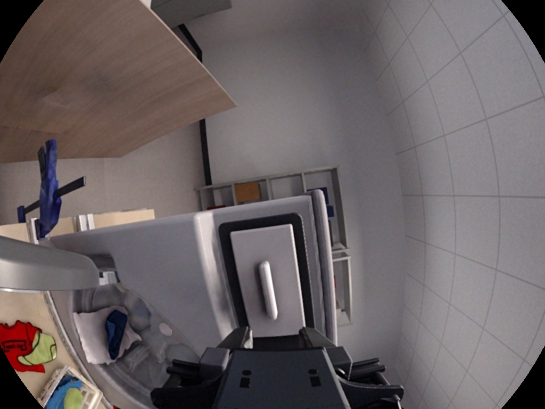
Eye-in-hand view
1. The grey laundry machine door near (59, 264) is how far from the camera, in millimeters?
69 millimeters.
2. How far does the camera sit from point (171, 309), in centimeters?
16.3 centimeters.
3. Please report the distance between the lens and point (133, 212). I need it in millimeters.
520 millimeters.
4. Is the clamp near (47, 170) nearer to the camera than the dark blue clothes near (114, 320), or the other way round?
The clamp.
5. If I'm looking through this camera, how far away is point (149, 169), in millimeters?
1648 millimeters.
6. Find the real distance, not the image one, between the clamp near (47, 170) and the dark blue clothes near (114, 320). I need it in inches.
10.9 inches.
